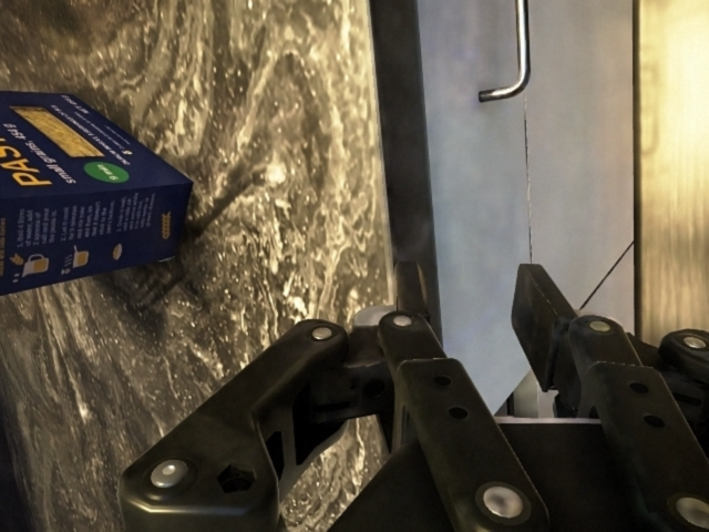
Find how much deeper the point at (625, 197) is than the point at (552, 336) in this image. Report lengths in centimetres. 63
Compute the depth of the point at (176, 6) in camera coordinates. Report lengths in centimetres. 24
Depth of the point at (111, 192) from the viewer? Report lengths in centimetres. 22
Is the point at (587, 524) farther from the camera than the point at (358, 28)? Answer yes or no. No
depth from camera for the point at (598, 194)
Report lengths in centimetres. 59
